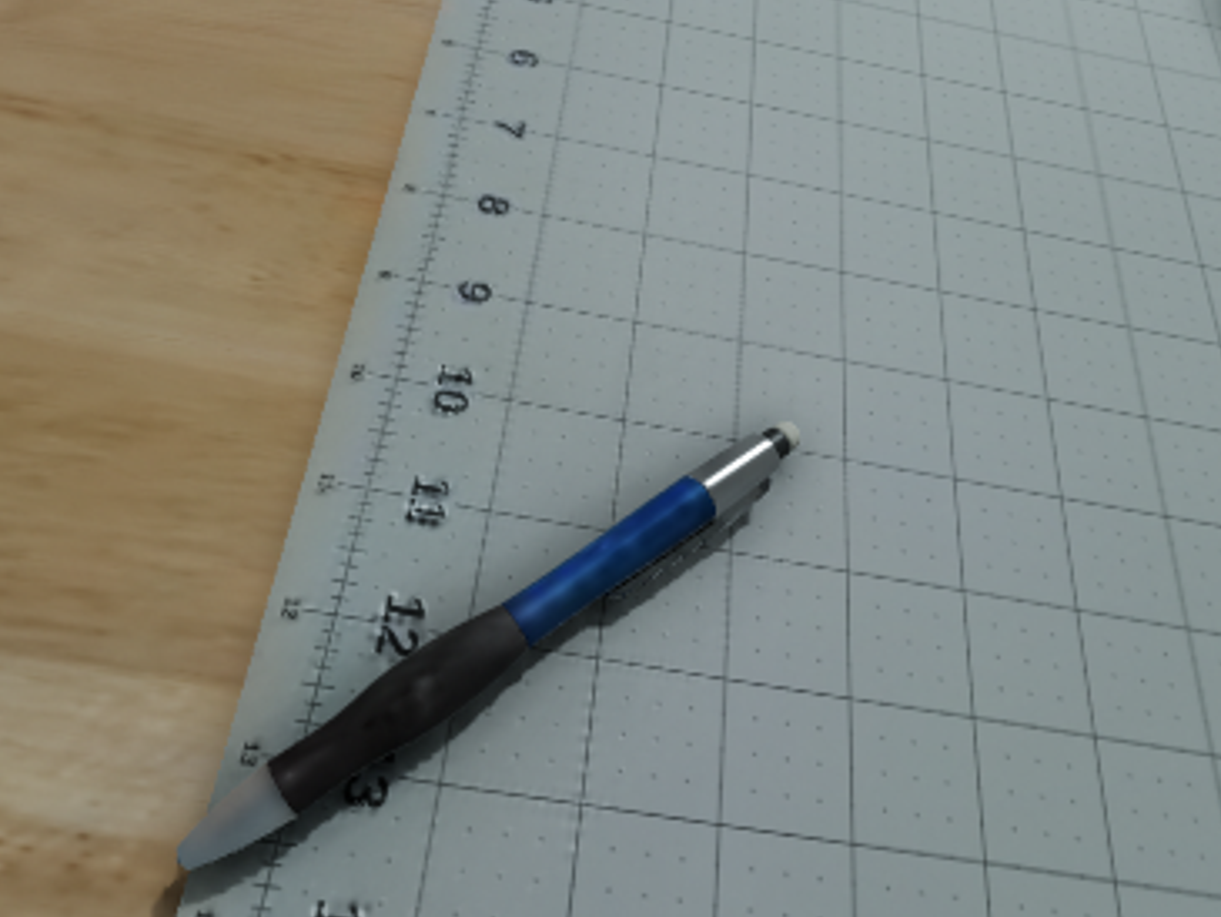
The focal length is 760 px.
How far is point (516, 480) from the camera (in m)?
0.16
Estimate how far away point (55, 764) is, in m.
0.13
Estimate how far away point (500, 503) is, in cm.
15.7
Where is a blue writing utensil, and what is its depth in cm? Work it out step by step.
Location: (620, 553)
Edge pixels: (177, 854), (799, 439)
Apparent size = √((799 − 177)² + (854 − 439)²) = 748 px
Physical size ≈ 13.4 cm
Depth = focal length × physical size ÷ apparent size = 760 × 13.4 ÷ 748 = 13.6 cm
